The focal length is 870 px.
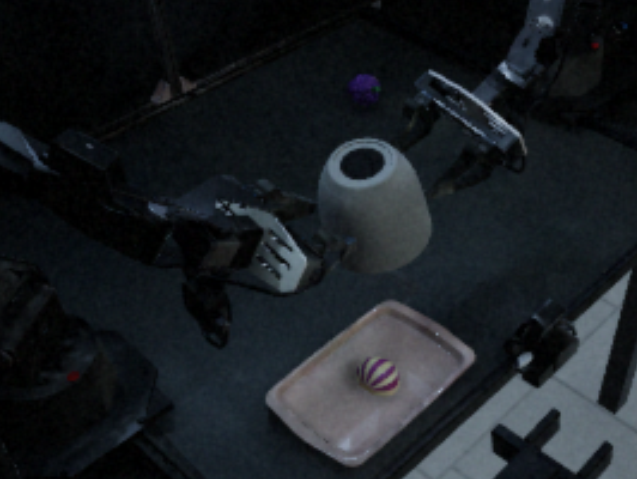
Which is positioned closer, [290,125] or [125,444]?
[125,444]

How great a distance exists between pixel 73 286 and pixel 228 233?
0.448 meters

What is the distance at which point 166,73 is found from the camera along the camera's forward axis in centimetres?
144.0

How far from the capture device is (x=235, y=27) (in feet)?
5.023

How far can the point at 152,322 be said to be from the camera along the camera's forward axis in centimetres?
111.7

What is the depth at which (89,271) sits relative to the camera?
119.4cm

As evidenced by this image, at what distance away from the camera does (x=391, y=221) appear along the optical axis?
91.9 cm

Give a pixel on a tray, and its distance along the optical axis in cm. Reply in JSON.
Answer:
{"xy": [319, 422], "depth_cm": 97.7}

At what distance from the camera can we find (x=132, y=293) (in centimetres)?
115.8

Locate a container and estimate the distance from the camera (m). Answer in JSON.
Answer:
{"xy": [367, 185], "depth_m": 0.902}

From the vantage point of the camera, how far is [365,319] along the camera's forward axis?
1.079 m

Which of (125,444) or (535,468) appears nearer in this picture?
(535,468)

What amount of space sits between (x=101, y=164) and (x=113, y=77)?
0.711 m

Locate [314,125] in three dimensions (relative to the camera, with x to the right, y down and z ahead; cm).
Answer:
(-0.2, -17.9, 142.0)

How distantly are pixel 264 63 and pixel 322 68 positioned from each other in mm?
100

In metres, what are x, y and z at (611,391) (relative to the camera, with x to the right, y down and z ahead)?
(0.641, 0.332, 1.829)

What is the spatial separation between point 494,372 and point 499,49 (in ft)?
2.494

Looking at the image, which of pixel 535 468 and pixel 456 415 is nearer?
pixel 535 468

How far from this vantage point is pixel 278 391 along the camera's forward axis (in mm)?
1007
